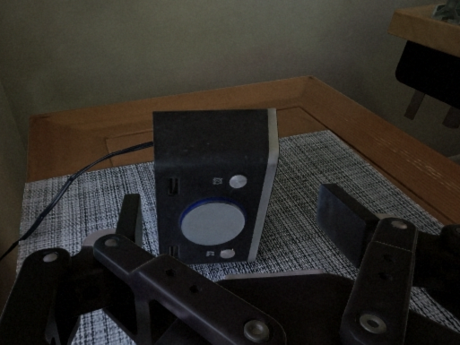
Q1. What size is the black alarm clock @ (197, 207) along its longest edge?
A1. Probably 105 millimetres.

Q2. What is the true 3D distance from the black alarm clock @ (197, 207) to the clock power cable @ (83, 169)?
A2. About 99 millimetres apart.

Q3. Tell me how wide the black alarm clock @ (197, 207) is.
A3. 68 millimetres or so.

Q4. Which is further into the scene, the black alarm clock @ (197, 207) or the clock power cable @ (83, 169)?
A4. My answer is the clock power cable.

